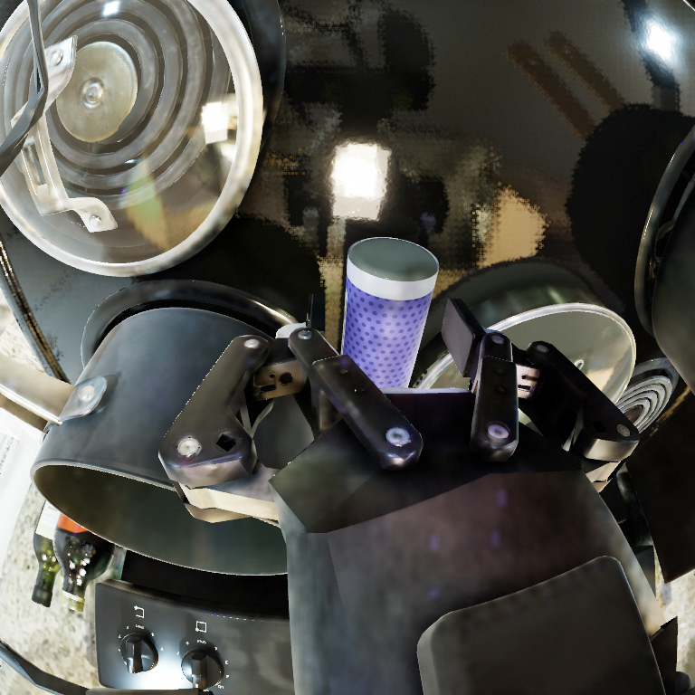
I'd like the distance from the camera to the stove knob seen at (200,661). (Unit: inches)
About 8.4in
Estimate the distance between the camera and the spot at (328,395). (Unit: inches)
About 3.7in
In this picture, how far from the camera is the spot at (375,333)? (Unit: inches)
About 6.5in
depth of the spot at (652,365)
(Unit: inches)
About 10.1in
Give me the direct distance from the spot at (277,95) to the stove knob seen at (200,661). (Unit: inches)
About 17.3in
